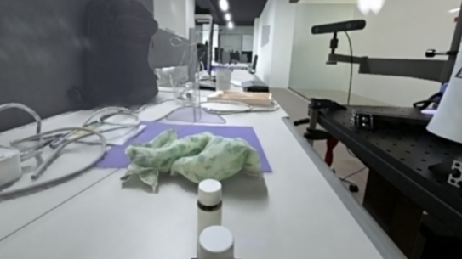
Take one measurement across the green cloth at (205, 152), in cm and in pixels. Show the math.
True span ≈ 18.9 cm
Opposite edges: (129, 164), (251, 146)
Span in pixels = sqrt((251 - 129)^2 + (164 - 146)^2) = 123 px
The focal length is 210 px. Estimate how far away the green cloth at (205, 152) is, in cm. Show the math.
Depth = focal length * true span / span in pixels = 210 * 18.9 / 123 = 32.3 cm
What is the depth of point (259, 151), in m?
0.453
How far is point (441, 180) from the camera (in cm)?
26.9
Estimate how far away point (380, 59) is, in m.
0.828
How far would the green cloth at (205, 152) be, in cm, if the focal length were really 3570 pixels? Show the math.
Depth = focal length * true span / span in pixels = 3570 * 18.9 / 123 = 548.6 cm
